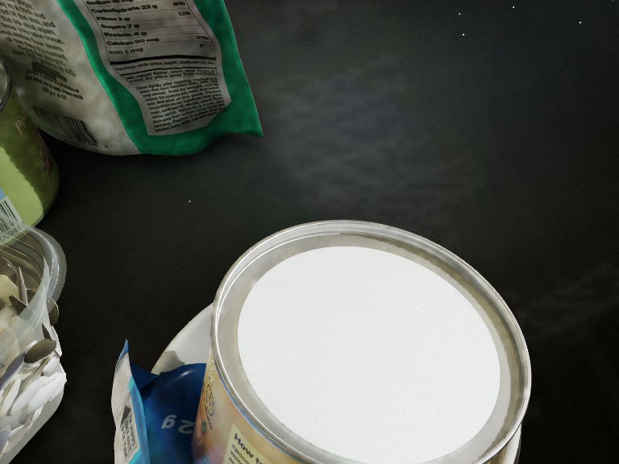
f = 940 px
true distance pixel (160, 416) to the small sealed tin @ (236, 439) (centimeters): 5.7
true distance pixel (32, 349) to pixel (258, 10) (centimeters): 27.5
true distance pixel (72, 295) to pixel (539, 425) (centimeters): 20.9
